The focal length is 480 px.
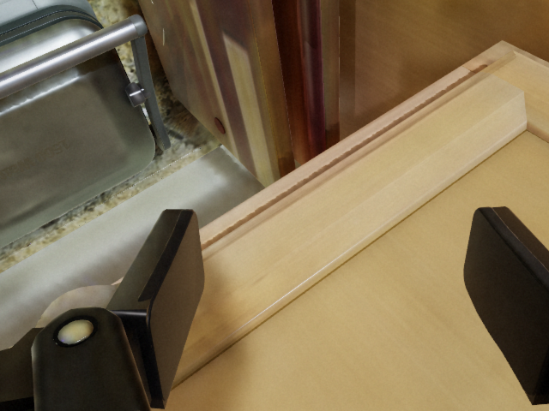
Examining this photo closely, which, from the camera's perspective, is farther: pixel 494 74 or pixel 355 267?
pixel 494 74

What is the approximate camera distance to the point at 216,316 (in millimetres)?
251

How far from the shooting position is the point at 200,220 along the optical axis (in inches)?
28.10

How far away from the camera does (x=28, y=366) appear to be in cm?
7.0

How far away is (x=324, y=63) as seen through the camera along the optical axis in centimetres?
50.4

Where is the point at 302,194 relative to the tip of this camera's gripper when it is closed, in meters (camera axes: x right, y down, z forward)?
(0.003, -0.013, 0.175)

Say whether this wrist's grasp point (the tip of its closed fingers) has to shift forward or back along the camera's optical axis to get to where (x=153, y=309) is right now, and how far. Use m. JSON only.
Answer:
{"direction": "back", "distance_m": 0.038}

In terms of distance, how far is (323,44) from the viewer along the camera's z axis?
0.49 m

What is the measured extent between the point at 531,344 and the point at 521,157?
0.810ft

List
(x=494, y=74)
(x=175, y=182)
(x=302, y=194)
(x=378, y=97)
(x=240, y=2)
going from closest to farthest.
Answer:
(x=302, y=194) → (x=494, y=74) → (x=240, y=2) → (x=378, y=97) → (x=175, y=182)

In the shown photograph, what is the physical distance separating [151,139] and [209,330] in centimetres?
47.5

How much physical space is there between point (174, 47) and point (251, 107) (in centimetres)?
19.6

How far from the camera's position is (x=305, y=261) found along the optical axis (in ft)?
0.87

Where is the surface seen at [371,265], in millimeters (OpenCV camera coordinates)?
(54, 33, 264)

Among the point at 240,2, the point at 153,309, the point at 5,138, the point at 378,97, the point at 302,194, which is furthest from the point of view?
the point at 378,97

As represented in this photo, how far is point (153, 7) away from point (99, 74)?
14.0 cm

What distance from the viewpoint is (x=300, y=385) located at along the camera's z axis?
0.753 ft

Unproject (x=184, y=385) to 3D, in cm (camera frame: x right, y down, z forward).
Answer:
(-4.5, 8.9, 23.8)

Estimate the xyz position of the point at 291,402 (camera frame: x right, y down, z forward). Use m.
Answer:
(0.008, 0.093, 0.225)

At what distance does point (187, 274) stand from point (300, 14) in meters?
0.44

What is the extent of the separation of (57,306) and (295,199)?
0.22 metres

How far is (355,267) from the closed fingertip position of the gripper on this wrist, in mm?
154

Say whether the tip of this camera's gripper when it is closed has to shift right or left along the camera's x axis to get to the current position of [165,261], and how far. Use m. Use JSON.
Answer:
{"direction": "left", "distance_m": 0.034}

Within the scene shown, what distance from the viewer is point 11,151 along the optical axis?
0.55m

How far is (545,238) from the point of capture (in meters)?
0.26

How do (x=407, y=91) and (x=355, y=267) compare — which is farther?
(x=407, y=91)

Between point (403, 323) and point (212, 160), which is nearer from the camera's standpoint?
point (403, 323)
